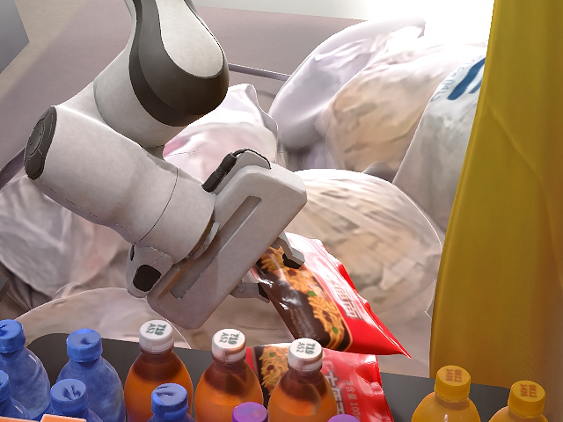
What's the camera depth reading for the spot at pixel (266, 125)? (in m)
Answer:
Around 2.47 metres
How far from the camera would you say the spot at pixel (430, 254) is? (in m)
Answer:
Around 2.10 metres
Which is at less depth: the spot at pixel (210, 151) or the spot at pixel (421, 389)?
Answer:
The spot at pixel (421, 389)
